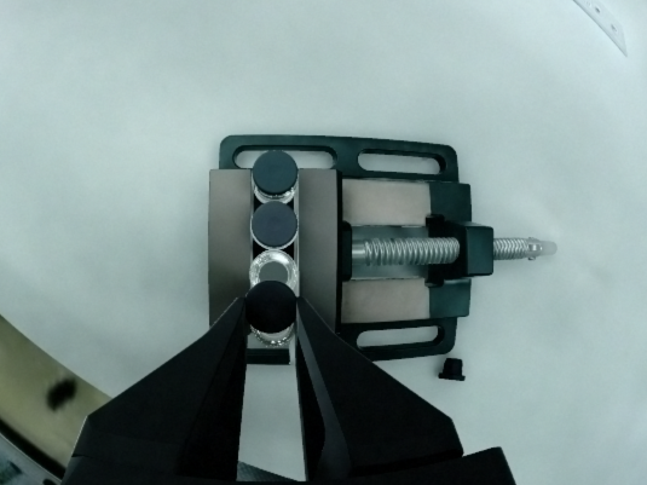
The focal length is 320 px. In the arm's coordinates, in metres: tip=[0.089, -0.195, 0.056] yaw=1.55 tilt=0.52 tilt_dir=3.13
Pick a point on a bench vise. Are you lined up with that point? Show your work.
Bench vise: at (330, 240)
Going straight down, the gripper lands at: (272, 297)
Offset right in the image ≈ 0.026 m
Offset up in the image ≈ 0.026 m
Image right, in the arm's axes = (cos(yaw), sin(yaw)) = (cos(1.55), sin(1.55)) = (0.021, 1.000)
Image up, in the arm's axes = (-sin(yaw), cos(yaw)) = (-1.000, 0.021)
Move = offset right × image right + offset up × image up = 0.026 × (0.021, 1.000) + 0.026 × (-1.000, 0.021) = (-0.025, 0.027) m
New position = tip + move = (0.089, -0.195) + (-0.025, 0.027) = (0.064, -0.168) m
Length of the move = √((-0.025)² + 0.027²) = 0.037 m
Lined up (within 0.02 m)? 0.037 ≥ 0.02, so no
